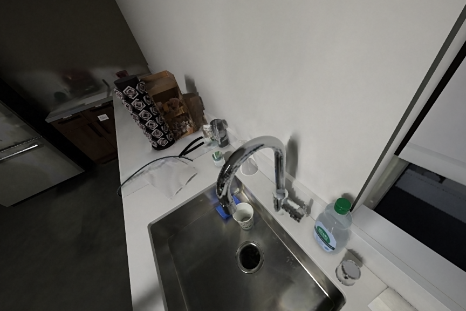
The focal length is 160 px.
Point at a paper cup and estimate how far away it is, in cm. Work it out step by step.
Position in the image: (244, 210)
Opposite edges: (242, 202), (242, 228)
Apparent size = 228 - 202 = 26 px
Real size: about 11.3 cm
Depth = focal length * real size / apparent size = 160 * 11.3 / 26 = 69.5 cm
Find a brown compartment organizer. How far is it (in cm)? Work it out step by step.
Position in the image: (169, 104)
Opposite edges: (158, 110), (182, 96)
Apparent size = sqrt((182 - 158)^2 + (110 - 96)^2) = 28 px
Real size: about 15.8 cm
Depth = focal length * real size / apparent size = 160 * 15.8 / 28 = 90.3 cm
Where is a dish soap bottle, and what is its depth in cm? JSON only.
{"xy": [333, 222], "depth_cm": 38.0}
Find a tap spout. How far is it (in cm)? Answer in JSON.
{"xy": [227, 202], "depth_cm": 34.9}
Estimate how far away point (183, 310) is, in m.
0.549
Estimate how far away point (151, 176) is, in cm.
84.2
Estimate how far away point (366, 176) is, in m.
0.330
